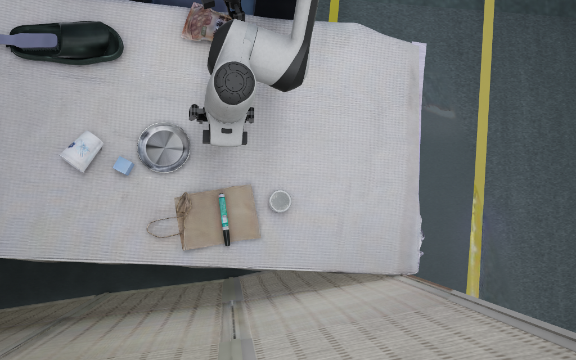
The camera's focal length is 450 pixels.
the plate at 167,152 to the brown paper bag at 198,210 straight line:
7.0 inches
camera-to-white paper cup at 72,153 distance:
43.2 inches
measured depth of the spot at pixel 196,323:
42.3 inches
